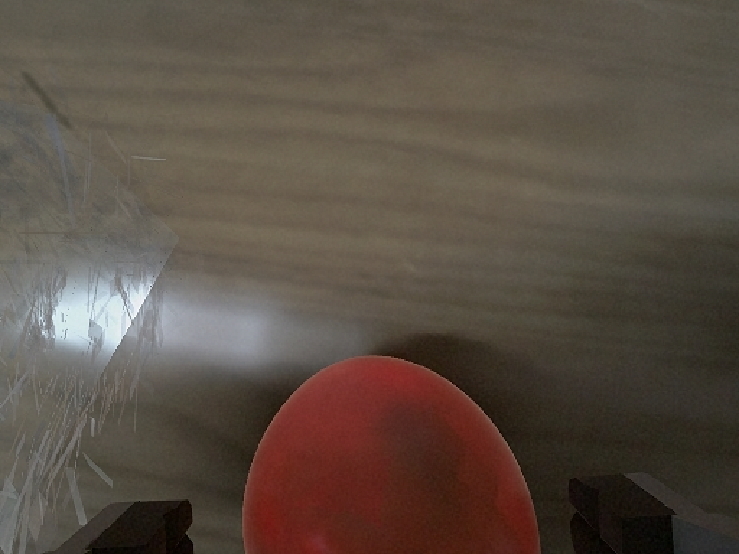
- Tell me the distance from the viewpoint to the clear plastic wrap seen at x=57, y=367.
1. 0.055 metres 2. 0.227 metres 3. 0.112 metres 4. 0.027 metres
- 3
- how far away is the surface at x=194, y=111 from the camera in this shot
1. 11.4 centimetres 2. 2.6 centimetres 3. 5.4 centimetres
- 1
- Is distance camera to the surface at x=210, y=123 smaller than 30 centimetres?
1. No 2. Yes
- 2
